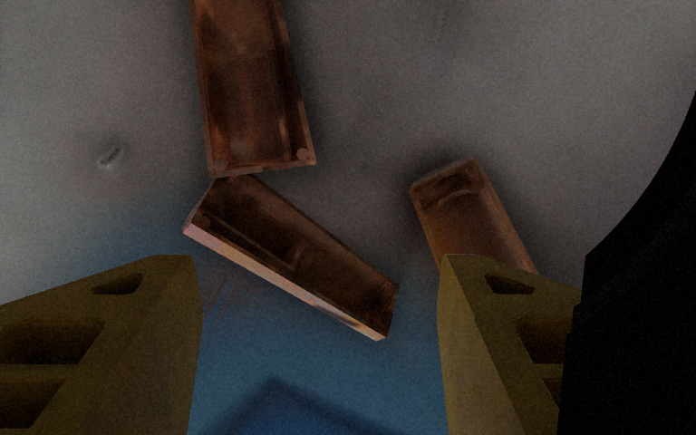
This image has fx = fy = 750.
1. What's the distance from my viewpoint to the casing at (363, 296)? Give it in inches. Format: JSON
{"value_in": 6.6}
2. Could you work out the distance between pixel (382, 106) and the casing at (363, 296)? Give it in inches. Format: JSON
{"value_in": 1.7}
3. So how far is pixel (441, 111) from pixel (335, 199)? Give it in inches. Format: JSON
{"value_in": 1.2}
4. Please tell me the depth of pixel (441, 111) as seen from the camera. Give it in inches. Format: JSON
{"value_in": 6.2}
